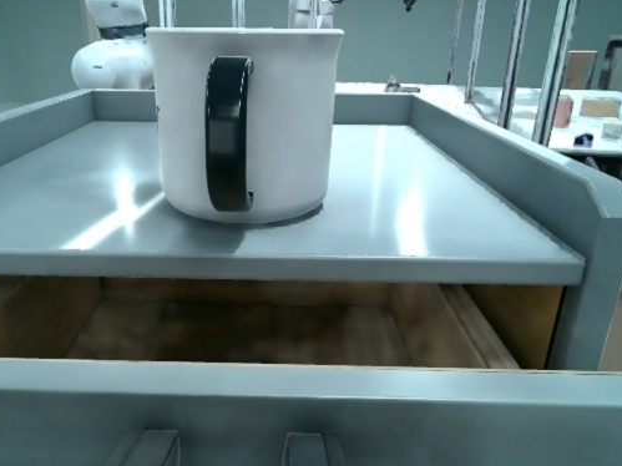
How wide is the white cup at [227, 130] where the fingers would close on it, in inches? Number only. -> 3
